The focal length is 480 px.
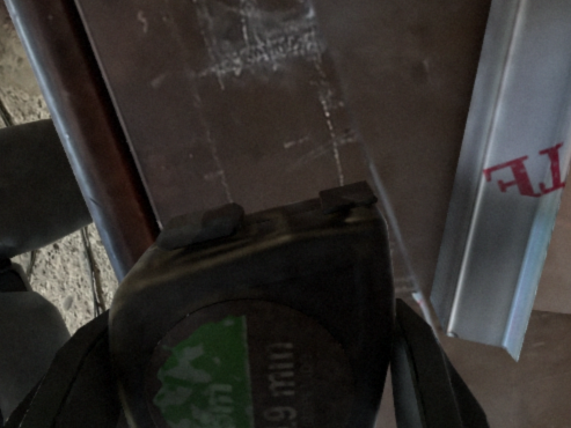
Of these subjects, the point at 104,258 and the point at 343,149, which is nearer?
the point at 343,149

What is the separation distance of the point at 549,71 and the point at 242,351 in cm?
15.8

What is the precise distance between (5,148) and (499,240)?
0.328m

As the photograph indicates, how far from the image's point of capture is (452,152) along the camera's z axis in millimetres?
237

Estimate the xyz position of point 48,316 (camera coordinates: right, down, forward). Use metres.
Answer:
(-0.177, 0.076, 0.362)

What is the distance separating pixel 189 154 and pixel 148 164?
2.2 cm

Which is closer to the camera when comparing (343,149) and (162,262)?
(162,262)

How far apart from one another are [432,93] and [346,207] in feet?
0.456

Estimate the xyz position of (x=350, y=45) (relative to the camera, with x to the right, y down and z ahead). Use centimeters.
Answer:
(3.1, -8.1, 22.5)

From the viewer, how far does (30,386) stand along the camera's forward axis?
322 millimetres

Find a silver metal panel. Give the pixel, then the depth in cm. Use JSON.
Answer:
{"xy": [554, 46], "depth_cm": 17.9}

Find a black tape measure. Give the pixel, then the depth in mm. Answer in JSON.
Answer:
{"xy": [220, 326], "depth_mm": 114}

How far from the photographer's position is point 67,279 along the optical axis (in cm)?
110.2

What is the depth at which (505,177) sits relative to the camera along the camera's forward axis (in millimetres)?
195

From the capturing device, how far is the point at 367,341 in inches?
4.56

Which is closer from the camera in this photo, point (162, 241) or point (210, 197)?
point (162, 241)

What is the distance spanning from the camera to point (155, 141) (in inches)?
9.56

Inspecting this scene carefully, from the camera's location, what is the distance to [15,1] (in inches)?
9.02

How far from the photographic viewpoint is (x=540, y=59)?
0.181m
